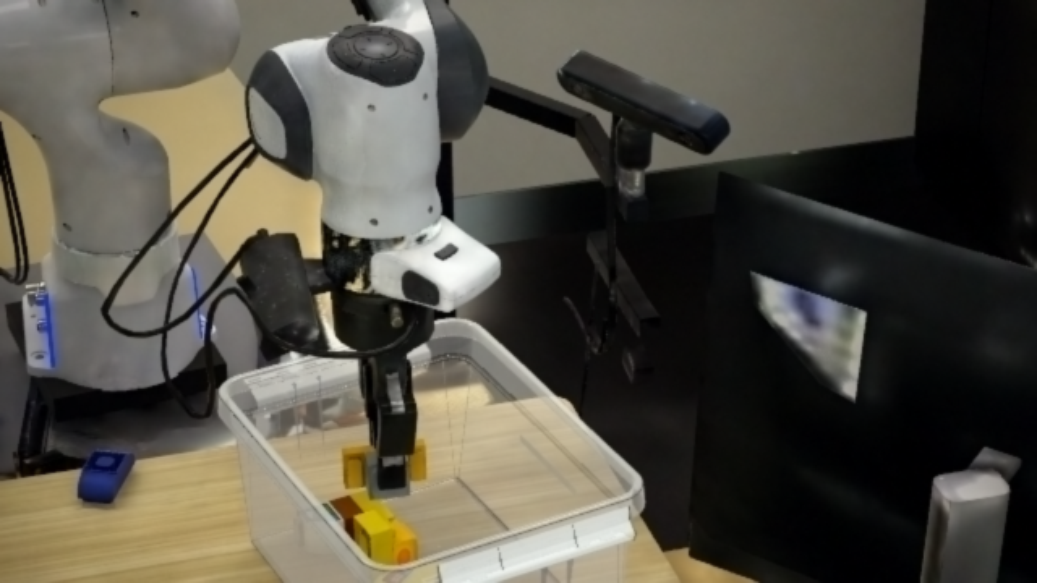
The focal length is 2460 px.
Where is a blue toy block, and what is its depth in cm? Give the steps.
Position in the image: (96, 478)
Edges: (85, 464), (122, 485)
Span in the image = √((122 - 85)² + (485 - 464)²) = 43 px
Actual span ≈ 3.7 cm
Depth = focal length × actual span / span in the image = 2460 × 3.7 / 43 = 211.7 cm
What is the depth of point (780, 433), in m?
1.906
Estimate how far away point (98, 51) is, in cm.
218.0
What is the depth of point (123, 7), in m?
2.178
